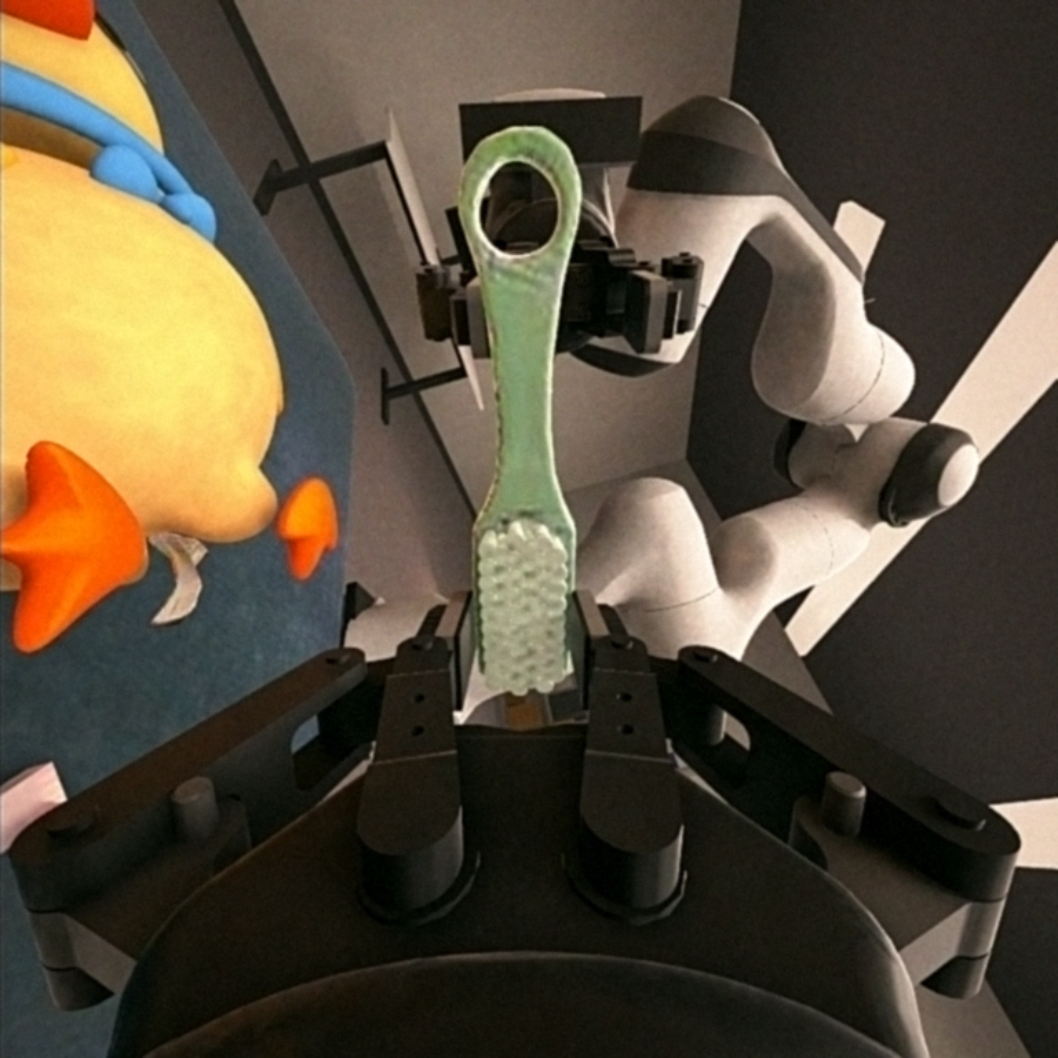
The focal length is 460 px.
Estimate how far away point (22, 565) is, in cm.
8.6
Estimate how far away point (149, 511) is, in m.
0.140
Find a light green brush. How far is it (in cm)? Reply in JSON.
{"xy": [536, 528], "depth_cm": 13.8}
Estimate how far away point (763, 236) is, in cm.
36.7
